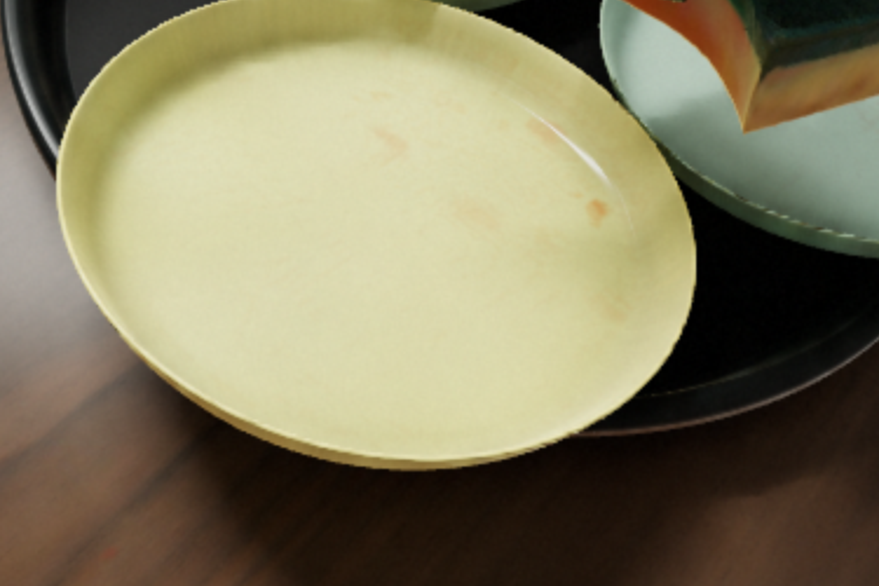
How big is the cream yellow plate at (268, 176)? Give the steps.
True size ~ 18.3 cm
Edge pixels: (65, 126), (681, 331)
Size in pixels = sqrt((681 - 65)**2 + (331 - 126)**2) = 649 px
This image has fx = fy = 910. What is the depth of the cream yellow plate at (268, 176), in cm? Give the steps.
Distance = focal length * true size / size in pixels = 910 * 18.3 / 649 = 25.7 cm
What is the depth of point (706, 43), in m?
0.243
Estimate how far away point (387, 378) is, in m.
0.239
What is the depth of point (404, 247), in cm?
27.3
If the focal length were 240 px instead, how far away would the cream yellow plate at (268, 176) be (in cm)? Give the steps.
Distance = focal length * true size / size in pixels = 240 * 18.3 / 649 = 6.8 cm
